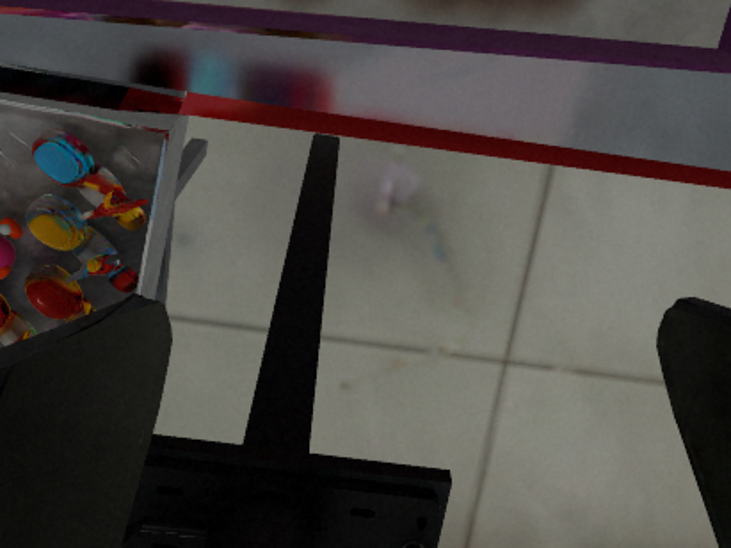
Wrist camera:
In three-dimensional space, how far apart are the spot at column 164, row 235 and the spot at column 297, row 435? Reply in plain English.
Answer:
The vector from the spot at column 164, row 235 to the spot at column 297, row 435 has a length of 9.2 inches.
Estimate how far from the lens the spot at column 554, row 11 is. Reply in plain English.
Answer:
The estimated depth of the spot at column 554, row 11 from the camera is 15.6 inches.
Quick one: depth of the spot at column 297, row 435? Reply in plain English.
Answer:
The range from the camera to the spot at column 297, row 435 is 20.9 inches.
